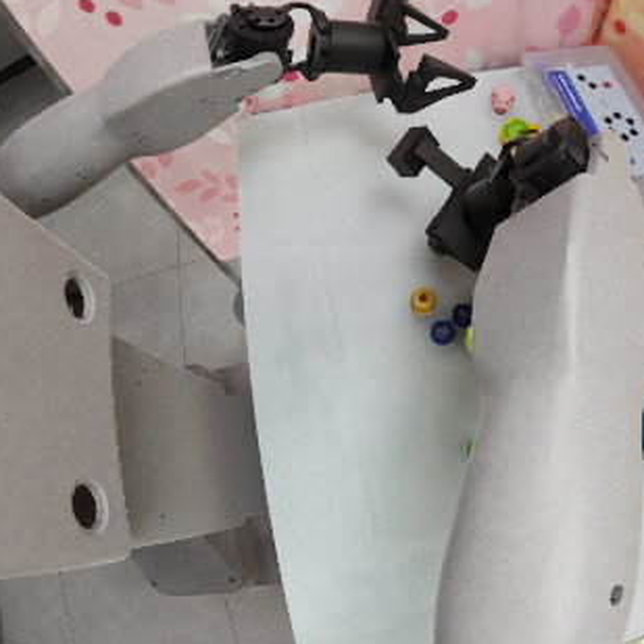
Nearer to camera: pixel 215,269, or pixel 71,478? Pixel 71,478.
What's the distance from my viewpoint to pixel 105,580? About 1263 millimeters.
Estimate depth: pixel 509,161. About 352 millimeters from the camera.
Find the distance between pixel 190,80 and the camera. I'd say 384 millimeters.
